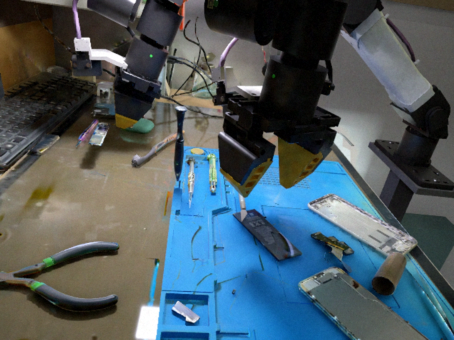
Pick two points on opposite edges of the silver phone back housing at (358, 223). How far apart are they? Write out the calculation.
Physical size ≈ 13.9 cm
Opposite edges: (315, 199), (408, 252)
Apparent size = √((408 − 315)² + (252 − 199)²) = 107 px
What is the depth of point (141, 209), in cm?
44.5
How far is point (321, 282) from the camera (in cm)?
36.2
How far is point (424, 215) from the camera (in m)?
1.234
